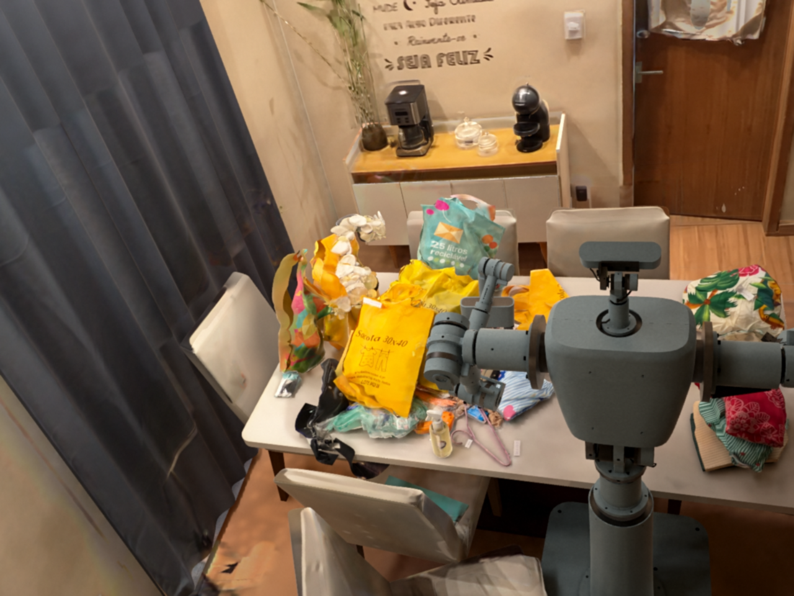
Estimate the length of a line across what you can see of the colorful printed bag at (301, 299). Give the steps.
True size ≈ 41.6 cm
Edges: (296, 252), (309, 371)
Size in the image = √((309 - 296)² + (371 - 252)²) = 120 px
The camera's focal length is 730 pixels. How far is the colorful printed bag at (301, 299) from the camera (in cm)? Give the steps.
Distance from the camera = focal length · true size / size in the image = 730 · 41.6 / 120 = 253.1 cm
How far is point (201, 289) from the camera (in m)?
2.926
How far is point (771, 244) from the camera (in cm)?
380.4
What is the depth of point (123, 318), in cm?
247.0
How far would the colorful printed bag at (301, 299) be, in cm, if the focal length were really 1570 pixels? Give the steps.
Distance from the camera = focal length · true size / size in the image = 1570 · 41.6 / 120 = 544.3 cm
